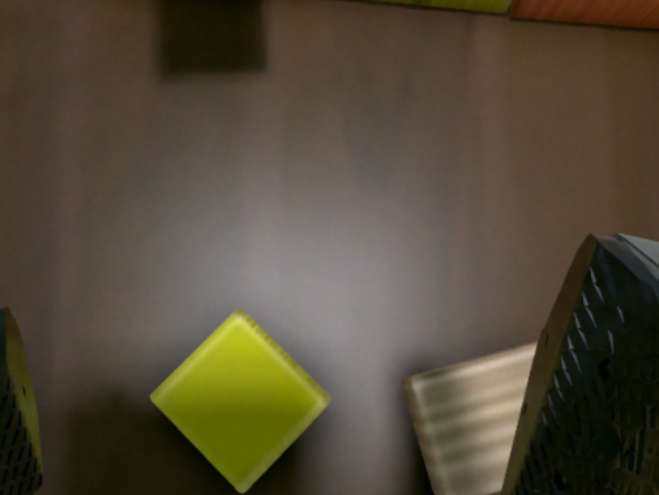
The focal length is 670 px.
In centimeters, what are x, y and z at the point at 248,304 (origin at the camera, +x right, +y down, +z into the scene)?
(-2.1, 1.5, 17.0)

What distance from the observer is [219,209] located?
17.4cm

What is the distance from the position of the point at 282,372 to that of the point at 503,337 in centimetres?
5.9

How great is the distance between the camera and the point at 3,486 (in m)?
0.076

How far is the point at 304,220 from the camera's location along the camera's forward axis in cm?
17.5

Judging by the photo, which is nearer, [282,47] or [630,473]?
[630,473]

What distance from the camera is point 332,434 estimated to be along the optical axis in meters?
0.164

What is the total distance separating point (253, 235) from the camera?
0.569 feet

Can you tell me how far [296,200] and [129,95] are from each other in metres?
0.054

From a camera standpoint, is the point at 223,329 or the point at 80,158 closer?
the point at 223,329

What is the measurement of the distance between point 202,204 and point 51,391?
0.061 meters

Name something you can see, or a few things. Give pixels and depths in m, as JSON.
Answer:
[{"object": "small yellow block", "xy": [255, 395], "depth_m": 0.151}]

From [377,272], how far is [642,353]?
11.3 centimetres

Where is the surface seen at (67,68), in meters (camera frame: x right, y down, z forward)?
(-0.072, -0.049, 0.179)

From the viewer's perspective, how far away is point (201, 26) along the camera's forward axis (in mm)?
184

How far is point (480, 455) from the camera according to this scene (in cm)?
15.2

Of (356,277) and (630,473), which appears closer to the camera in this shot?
(630,473)

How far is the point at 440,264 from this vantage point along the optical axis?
0.575ft
